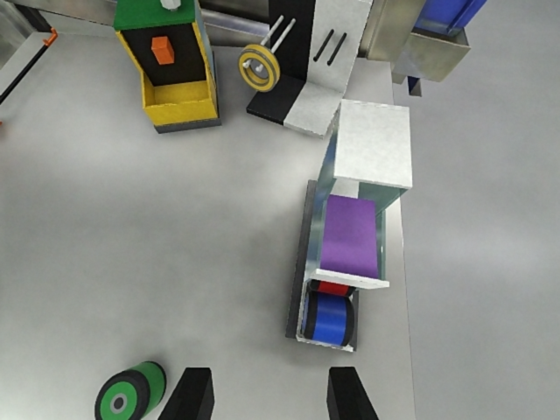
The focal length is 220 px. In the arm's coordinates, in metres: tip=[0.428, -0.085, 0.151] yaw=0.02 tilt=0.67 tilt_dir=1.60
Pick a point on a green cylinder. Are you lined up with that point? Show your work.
Green cylinder: pixel (149, 381)
Where the gripper would land if lowered vertically: (275, 340)
Offset right in the image ≈ -0.099 m
Offset up in the image ≈ -0.024 m
Image right, in the arm's axes = (cos(yaw), sin(yaw)) = (cos(0.02), sin(0.02)) = (1.000, 0.020)
Image up, in the arm's axes = (-sin(yaw), cos(yaw)) = (-0.020, 1.000)
Move = offset right · image right + offset up · image up = -0.099 · (1.000, 0.020) + (-0.024) · (-0.020, 1.000) = (-0.099, -0.026) m
Target = tip + move = (0.428, -0.085) + (-0.099, -0.026) = (0.329, -0.111) m
Length of the move = √((-0.099)² + (-0.026)²) = 0.102 m
Lined up (within 0.02 m)? 0.102 ≥ 0.02, so no
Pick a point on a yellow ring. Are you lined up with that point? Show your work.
Yellow ring: pixel (256, 53)
Where the gripper would land if lowered vertically: (275, 340)
Offset right in the image ≈ -0.020 m
Offset up in the image ≈ 0.261 m
Image right, in the arm's axes = (cos(yaw), sin(yaw)) = (cos(0.02), sin(0.02)) = (1.000, 0.020)
Image up, in the arm's axes = (-sin(yaw), cos(yaw)) = (-0.020, 1.000)
Move = offset right · image right + offset up · image up = -0.020 · (1.000, 0.020) + 0.261 · (-0.020, 1.000) = (-0.025, 0.261) m
Target = tip + move = (0.428, -0.085) + (-0.025, 0.261) = (0.403, 0.176) m
Length of the move = √((-0.025)² + 0.261²) = 0.262 m
Lined up (within 0.02 m)? 0.262 ≥ 0.02, so no
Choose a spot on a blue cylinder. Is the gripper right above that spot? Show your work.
Blue cylinder: pixel (329, 311)
Where the gripper would land if lowered vertically: (275, 340)
Offset right in the image ≈ 0.042 m
Offset up in the image ≈ 0.028 m
Image right, in the arm's axes = (cos(yaw), sin(yaw)) = (cos(0.02), sin(0.02)) = (1.000, 0.020)
Image up, in the arm's axes = (-sin(yaw), cos(yaw)) = (-0.020, 1.000)
Move = offset right · image right + offset up · image up = 0.042 · (1.000, 0.020) + 0.028 · (-0.020, 1.000) = (0.041, 0.029) m
Target = tip + move = (0.428, -0.085) + (0.041, 0.029) = (0.469, -0.056) m
Length of the move = √(0.041² + 0.029²) = 0.050 m
Lined up (within 0.02 m)? 0.050 ≥ 0.02, so no
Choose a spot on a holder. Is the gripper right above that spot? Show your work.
Holder: pixel (382, 144)
Where the gripper would land if lowered vertically: (275, 340)
Offset right in the image ≈ 0.068 m
Offset up in the image ≈ 0.125 m
Image right, in the arm's axes = (cos(yaw), sin(yaw)) = (cos(0.02), sin(0.02)) = (1.000, 0.020)
Image up, in the arm's axes = (-sin(yaw), cos(yaw)) = (-0.020, 1.000)
Move = offset right · image right + offset up · image up = 0.068 · (1.000, 0.020) + 0.125 · (-0.020, 1.000) = (0.066, 0.126) m
Target = tip + move = (0.428, -0.085) + (0.066, 0.126) = (0.494, 0.041) m
Length of the move = √(0.066² + 0.126²) = 0.142 m
Lined up (within 0.02 m)? 0.142 ≥ 0.02, so no
